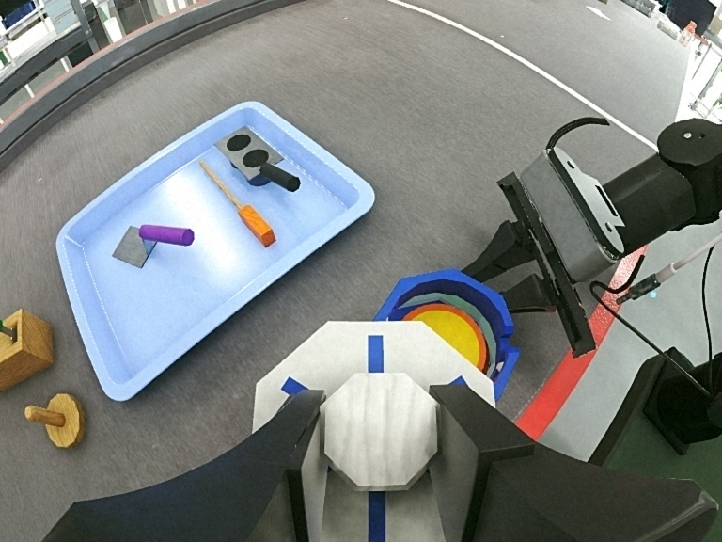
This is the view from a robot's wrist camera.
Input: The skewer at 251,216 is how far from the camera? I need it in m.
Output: About 0.340 metres.
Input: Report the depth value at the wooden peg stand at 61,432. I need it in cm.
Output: About 23.4 centimetres.
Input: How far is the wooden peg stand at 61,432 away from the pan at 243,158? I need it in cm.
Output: About 37.4 centimetres.
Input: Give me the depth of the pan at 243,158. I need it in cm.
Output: About 37.3 centimetres.
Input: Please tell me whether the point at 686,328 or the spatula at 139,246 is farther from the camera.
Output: The point at 686,328.
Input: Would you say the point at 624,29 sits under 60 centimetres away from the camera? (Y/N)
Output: N.
